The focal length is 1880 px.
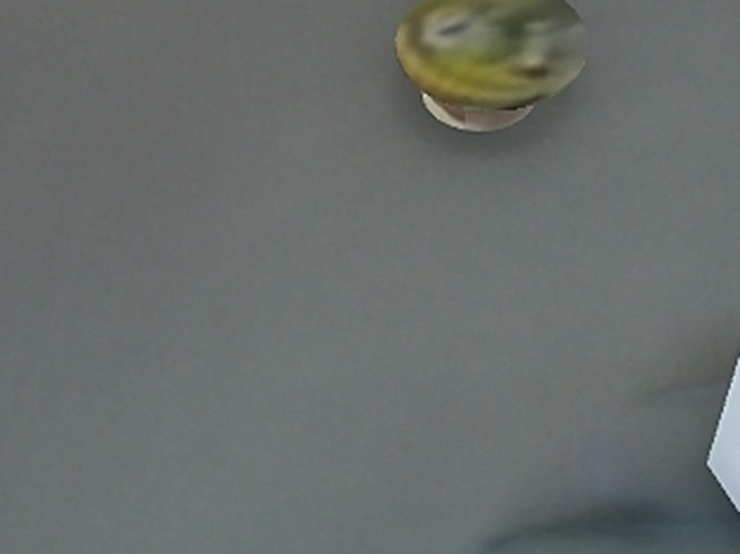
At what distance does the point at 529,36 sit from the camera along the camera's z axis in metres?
0.504

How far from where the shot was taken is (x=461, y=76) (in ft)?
1.616

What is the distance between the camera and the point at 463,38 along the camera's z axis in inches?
19.75

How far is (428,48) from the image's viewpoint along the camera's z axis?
19.65 inches

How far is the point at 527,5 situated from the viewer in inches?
20.15

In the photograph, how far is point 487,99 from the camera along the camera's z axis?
1.599ft
